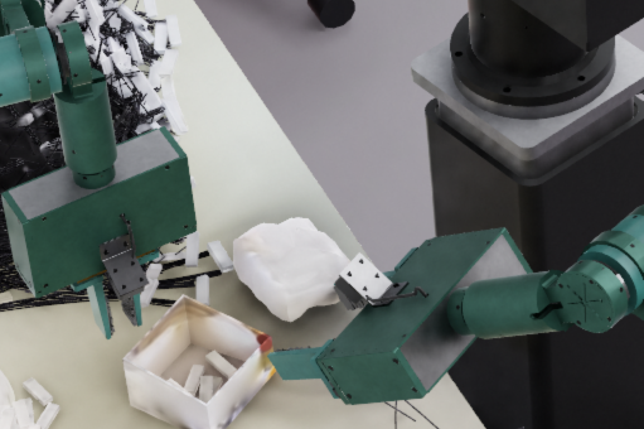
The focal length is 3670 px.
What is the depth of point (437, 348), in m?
2.68
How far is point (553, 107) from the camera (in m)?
2.96
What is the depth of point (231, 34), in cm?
466.5
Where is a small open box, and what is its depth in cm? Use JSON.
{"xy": [178, 348], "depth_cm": 320.3}
